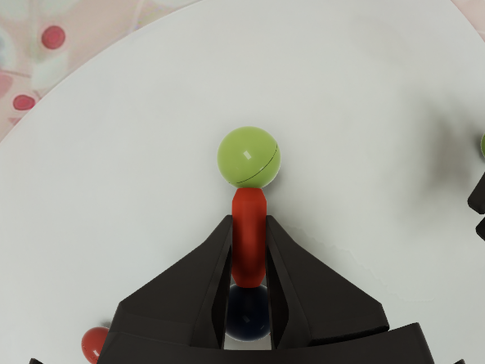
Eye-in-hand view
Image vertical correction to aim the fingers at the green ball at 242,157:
Up
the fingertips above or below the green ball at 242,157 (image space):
Below
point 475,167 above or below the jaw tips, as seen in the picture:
Above
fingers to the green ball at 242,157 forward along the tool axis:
8 mm
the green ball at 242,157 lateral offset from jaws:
3 mm left
